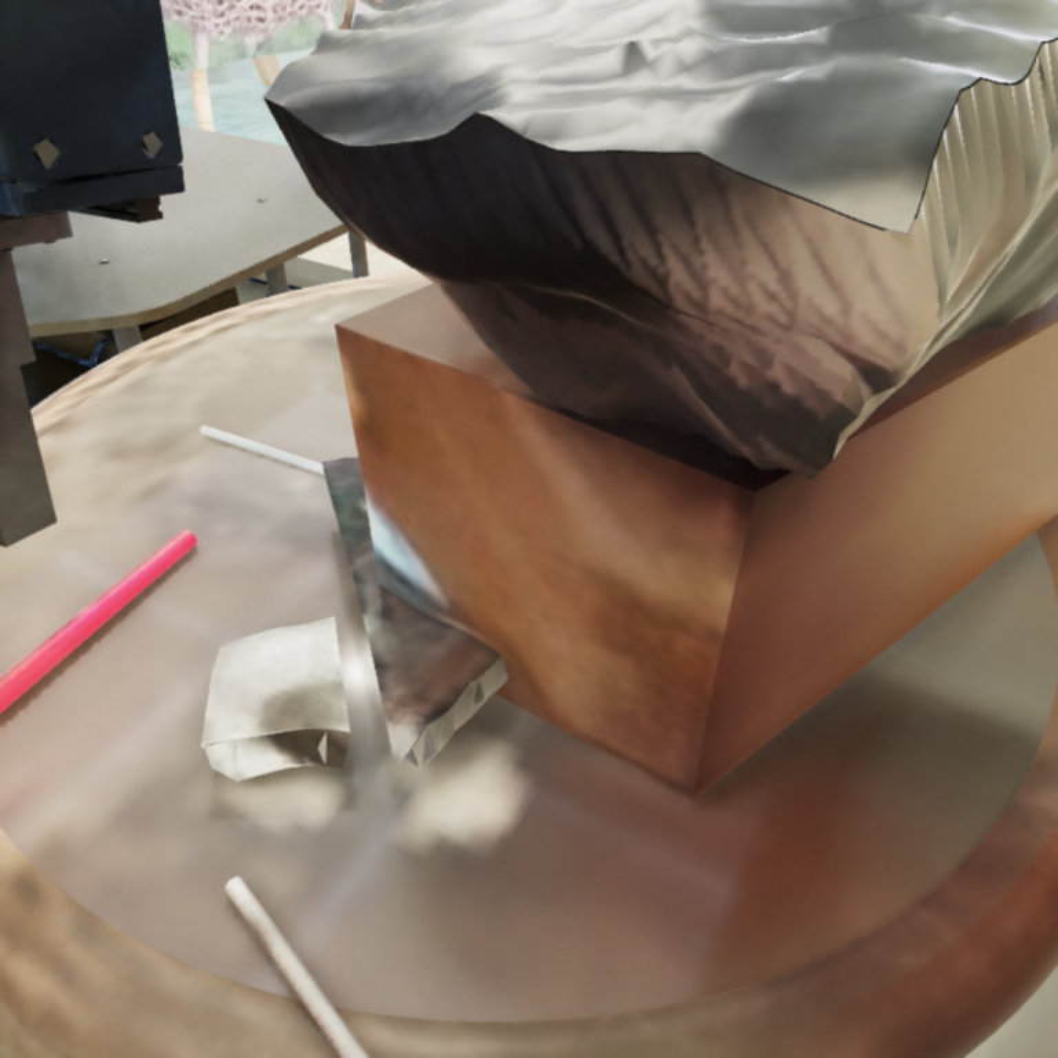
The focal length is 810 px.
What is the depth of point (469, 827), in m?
0.24
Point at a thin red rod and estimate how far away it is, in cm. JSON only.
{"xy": [22, 679], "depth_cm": 27.4}
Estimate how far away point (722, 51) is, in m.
0.14
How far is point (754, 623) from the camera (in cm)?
20.5
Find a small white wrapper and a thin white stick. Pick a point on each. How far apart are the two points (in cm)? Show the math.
Small white wrapper: pixel (289, 714), depth ≈ 24.8 cm
Thin white stick: pixel (273, 934), depth ≈ 21.3 cm
Gap across the image ≈ 5.0 cm
Depth gap = 24.8 − 21.3 = 3.5 cm
Straight-line distance = √(gap across the image² + depth gap²) = √(5.0² + 3.5²) = 6.1 cm
